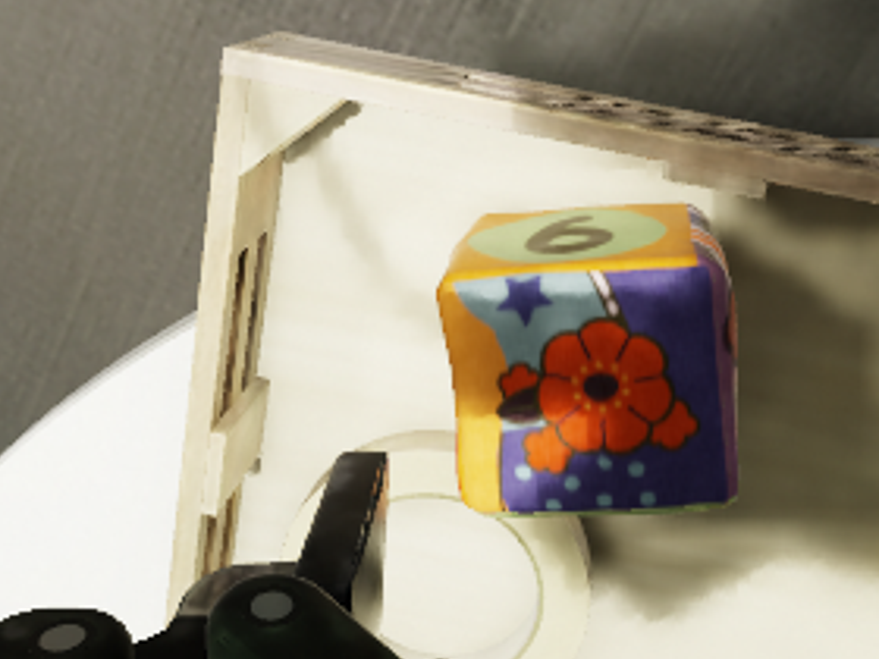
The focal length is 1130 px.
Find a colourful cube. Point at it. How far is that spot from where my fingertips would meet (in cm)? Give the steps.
Where the fingertips would meet: at (680, 482), depth ≈ 16.9 cm
Colourful cube: at (569, 368), depth ≈ 31.3 cm
Forward = object depth − fingertip depth = 31.3 − 16.9 = 14.4 cm
Right of the fingertips ≈ -0.9 cm
Down from the fingertips ≈ 0.0 cm
Distance = √(forward² + right² + down²) = √(14.4² + (-0.9)² + 0.0²) = 14.4 cm
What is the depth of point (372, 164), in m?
0.38
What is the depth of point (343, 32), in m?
1.11
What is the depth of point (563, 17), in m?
1.09
